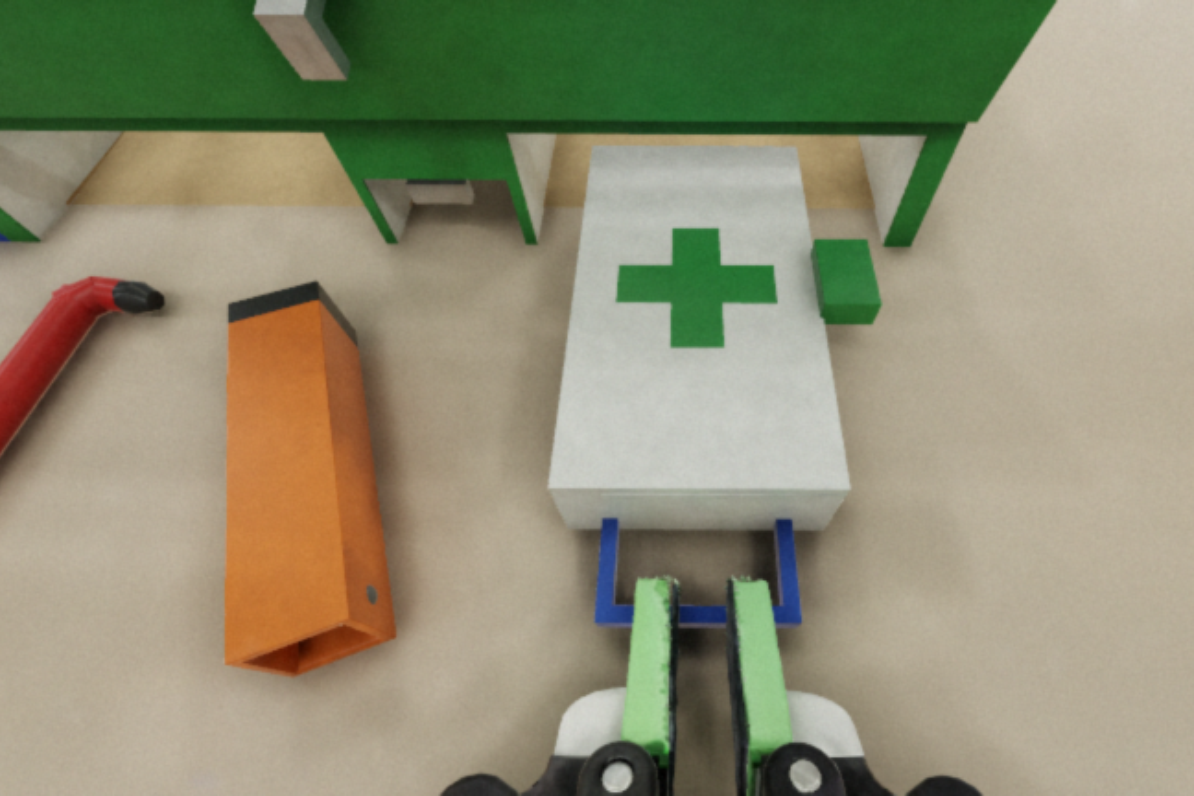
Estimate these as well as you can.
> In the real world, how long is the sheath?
4.0 in
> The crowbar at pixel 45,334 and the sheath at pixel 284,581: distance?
5.2 in
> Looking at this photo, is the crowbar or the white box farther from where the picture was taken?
the crowbar
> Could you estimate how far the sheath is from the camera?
4.9 in
